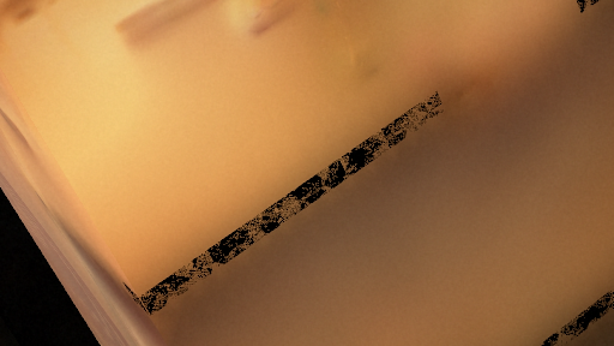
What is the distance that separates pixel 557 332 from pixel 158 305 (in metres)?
0.54

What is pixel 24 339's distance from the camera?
88.60 inches

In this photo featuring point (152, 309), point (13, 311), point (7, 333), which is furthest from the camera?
point (7, 333)

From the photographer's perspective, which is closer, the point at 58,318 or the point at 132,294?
the point at 132,294

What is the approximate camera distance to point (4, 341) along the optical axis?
2609 millimetres

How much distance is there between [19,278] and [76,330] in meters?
0.14

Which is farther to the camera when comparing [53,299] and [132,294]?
[53,299]

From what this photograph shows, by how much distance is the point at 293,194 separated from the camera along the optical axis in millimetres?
1551

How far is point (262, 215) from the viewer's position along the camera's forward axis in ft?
5.06

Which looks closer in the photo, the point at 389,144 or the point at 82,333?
the point at 389,144

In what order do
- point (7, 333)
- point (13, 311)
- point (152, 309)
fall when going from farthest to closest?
point (7, 333) → point (13, 311) → point (152, 309)

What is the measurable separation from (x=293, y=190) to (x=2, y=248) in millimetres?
784

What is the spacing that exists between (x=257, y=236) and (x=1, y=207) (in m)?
0.74

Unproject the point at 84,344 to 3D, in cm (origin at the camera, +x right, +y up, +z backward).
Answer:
(-35.3, -27.1, -230.2)

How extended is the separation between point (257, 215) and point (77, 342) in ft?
2.78

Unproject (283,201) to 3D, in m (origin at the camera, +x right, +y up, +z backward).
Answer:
(-0.025, -0.030, -1.548)

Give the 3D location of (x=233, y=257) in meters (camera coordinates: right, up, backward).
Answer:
(-0.078, -0.090, -1.540)

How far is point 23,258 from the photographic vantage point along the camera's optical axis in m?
2.21

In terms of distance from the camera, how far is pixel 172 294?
4.982 feet

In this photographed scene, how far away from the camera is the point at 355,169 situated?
1.58 m

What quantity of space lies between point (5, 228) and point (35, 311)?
14.9cm

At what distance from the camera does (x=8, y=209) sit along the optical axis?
2.17 metres

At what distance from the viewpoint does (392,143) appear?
1.59 m
